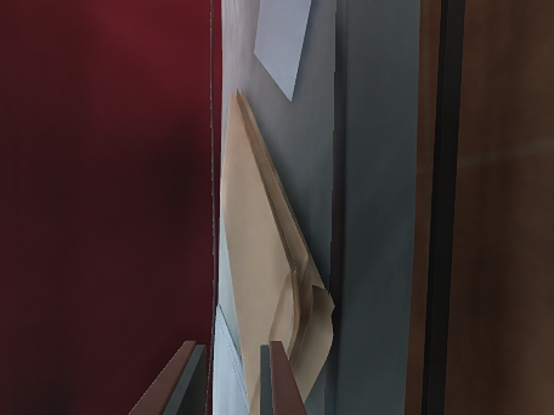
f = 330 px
Prompt: Would the tan envelope at (267, 299) be more than 20cm from the camera in this shot?
Response: No.

Prompt: Would pixel (356, 352) be more than 25cm from the camera in this shot?
Response: No.

Prompt: Would pixel (300, 119) be more than 7.6cm from the camera in this shot?
Response: Yes.

Prompt: Would pixel (459, 27) be more than 30cm from the camera in this shot?
Response: Yes.

Prompt: Would pixel (54, 271) be more than 30cm from the camera in this shot?
Response: Yes.

Prompt: Would pixel (24, 33) be more than 100cm from the camera in this shot?
Response: No.

Prompt: Looking at this photo, what's the depth of pixel (92, 382)?
Response: 64.8cm.

